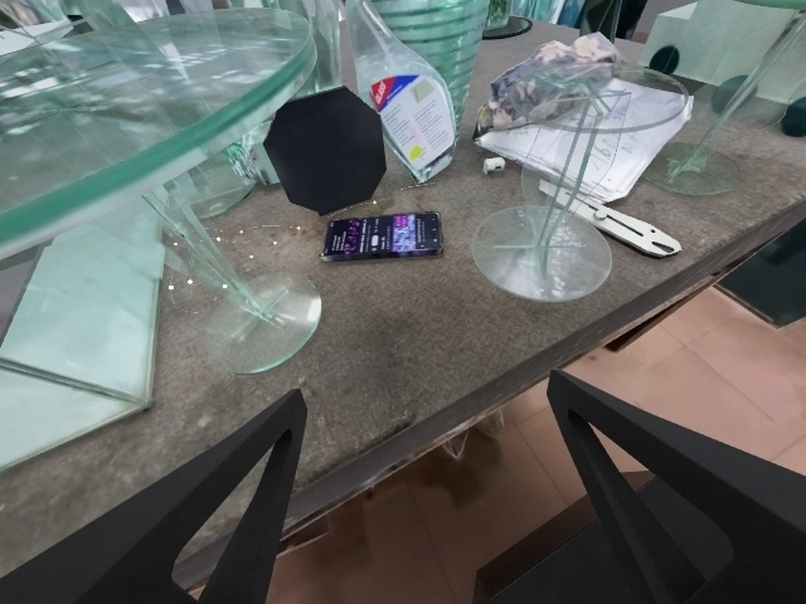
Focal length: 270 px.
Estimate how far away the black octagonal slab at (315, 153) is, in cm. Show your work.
Actual span: about 14.2 cm
Endpoints: (274, 168), (382, 131)
Span in the image = sqrt((382 - 274)^2 + (168 - 131)^2) = 114 px
Distance from the camera = focal length * actual span / span in the image = 270 * 14.2 / 114 = 33.6 cm
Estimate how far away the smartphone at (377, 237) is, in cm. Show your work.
Actual span: about 15.4 cm
Endpoints: (322, 242), (443, 232)
Span in the image = sqrt((443 - 322)^2 + (242 - 232)^2) = 121 px
Distance from the camera = focal length * actual span / span in the image = 270 * 15.4 / 121 = 34.4 cm
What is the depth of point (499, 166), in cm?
40.0
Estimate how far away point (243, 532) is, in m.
0.084
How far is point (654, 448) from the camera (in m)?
0.063
